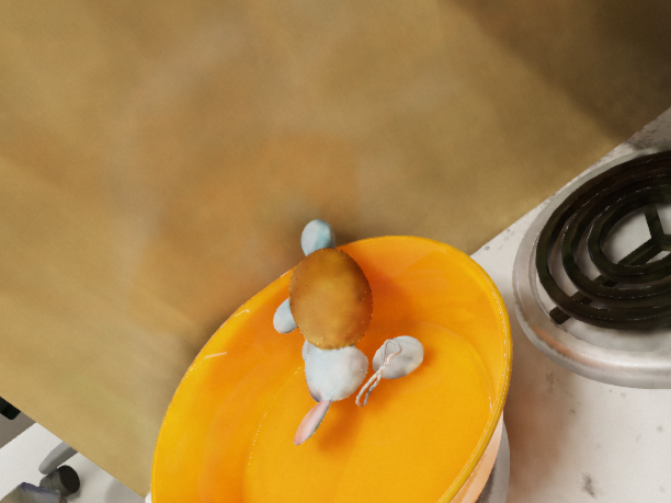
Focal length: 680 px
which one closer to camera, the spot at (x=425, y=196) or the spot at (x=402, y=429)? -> spot at (x=402, y=429)
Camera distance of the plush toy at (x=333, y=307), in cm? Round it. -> 28
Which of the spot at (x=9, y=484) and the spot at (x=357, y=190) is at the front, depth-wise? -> spot at (x=357, y=190)
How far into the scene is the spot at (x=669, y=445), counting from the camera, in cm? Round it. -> 24
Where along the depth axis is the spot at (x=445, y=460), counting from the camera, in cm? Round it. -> 26
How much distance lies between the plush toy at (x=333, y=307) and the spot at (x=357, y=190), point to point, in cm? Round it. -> 7
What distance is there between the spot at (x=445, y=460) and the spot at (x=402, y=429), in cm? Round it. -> 3
